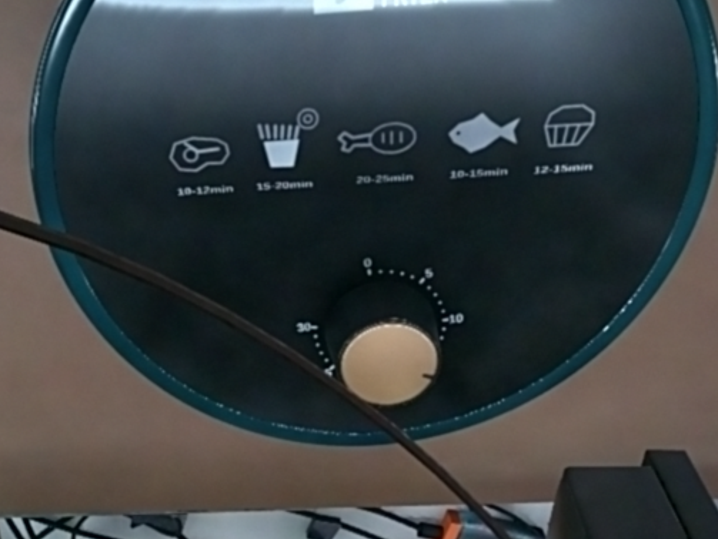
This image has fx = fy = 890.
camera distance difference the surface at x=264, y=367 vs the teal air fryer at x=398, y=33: 5.0 centimeters
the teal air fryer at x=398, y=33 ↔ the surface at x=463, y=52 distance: 2.0 centimeters
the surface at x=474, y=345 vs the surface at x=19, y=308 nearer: the surface at x=474, y=345
